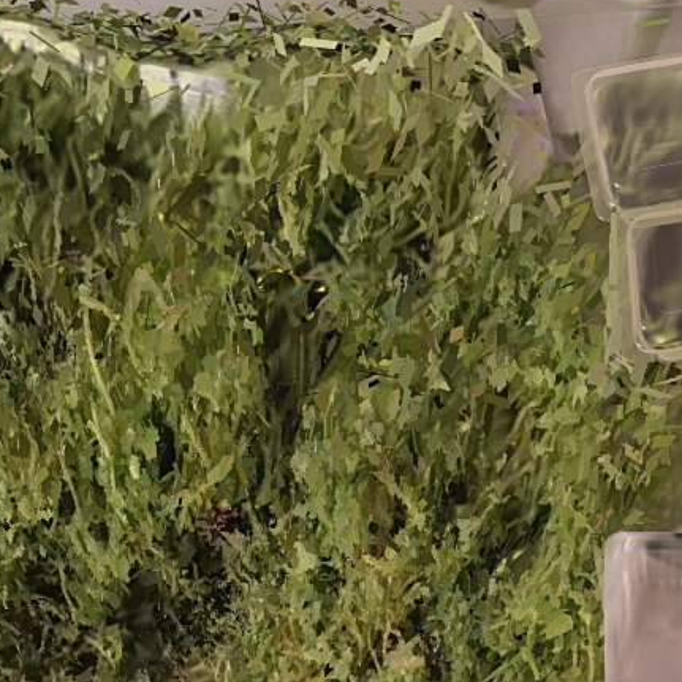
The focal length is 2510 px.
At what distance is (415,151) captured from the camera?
166.8 centimetres

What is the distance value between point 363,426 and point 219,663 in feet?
0.572

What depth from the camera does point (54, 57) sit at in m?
1.645

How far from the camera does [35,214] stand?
1592mm

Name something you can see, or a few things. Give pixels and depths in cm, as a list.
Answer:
- small clear container [679, 143]: 165.3 cm

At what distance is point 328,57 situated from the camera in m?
1.672

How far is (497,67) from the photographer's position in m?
1.693

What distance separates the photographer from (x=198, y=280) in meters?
1.577

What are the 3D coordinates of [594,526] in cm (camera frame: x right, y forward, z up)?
(15.7, 155.6, -11.5)

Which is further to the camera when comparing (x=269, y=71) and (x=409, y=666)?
(x=269, y=71)

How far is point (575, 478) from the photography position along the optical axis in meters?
1.578

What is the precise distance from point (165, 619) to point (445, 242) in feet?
1.032

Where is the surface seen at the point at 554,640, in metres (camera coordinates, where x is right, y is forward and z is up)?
(0.130, 1.528, -0.183)

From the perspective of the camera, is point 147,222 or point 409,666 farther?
point 147,222

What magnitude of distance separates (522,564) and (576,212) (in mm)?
274

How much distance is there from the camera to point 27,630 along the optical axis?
5.104 ft

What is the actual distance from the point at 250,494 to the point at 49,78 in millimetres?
301
